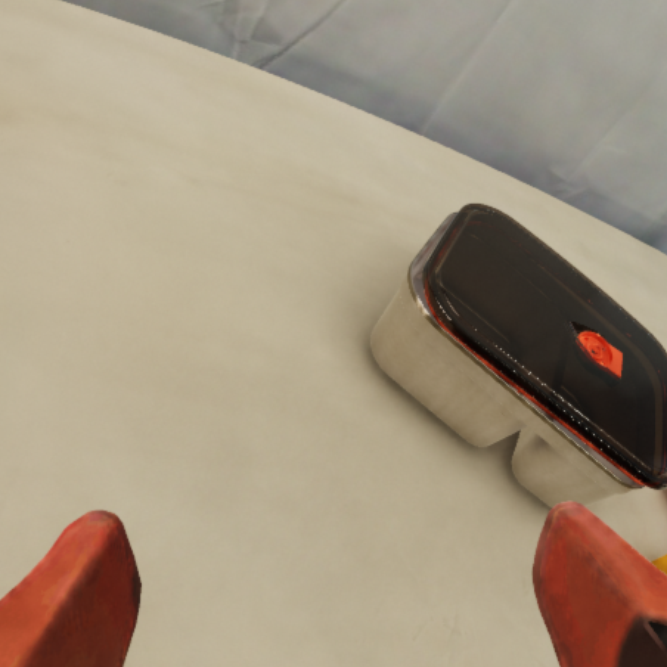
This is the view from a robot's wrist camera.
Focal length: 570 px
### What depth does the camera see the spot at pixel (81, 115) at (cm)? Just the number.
35.7

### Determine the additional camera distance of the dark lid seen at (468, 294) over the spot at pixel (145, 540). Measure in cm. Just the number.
9.2

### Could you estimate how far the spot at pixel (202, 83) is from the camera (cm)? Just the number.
45.7

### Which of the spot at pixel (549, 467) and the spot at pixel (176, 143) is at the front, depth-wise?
spot at pixel (549, 467)

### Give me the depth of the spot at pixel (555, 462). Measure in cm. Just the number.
32.5

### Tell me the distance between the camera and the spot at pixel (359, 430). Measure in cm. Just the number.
32.4

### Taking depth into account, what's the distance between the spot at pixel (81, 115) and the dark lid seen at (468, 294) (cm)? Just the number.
29.2

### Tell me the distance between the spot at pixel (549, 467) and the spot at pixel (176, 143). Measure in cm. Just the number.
34.0

